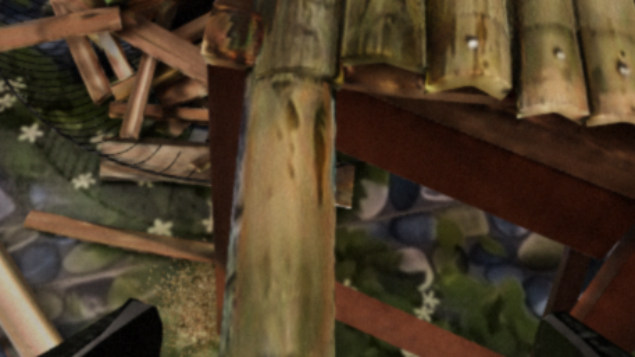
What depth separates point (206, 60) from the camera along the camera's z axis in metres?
0.257

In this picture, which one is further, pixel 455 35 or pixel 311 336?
pixel 455 35

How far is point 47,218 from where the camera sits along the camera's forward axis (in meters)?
0.638

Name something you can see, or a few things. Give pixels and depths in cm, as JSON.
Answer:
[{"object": "long pale stick", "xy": [18, 317], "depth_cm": 59.1}, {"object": "brown stick", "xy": [192, 252], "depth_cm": 62.3}]

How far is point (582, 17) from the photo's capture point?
261mm

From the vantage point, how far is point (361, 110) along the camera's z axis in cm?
30.0

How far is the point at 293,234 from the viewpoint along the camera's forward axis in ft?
0.692

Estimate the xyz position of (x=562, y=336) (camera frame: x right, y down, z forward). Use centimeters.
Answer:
(4.5, 2.9, 12.6)

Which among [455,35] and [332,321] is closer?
[332,321]

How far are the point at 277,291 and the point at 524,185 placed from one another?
0.136 meters

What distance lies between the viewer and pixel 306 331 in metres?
0.195

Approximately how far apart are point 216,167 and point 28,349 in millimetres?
302

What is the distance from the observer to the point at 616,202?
272mm

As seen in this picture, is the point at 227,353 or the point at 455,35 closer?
the point at 227,353

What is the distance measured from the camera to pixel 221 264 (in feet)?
1.554

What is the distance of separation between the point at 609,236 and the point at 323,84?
14.1 centimetres

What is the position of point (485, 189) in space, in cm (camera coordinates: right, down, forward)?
(7.4, 0.5, 30.4)
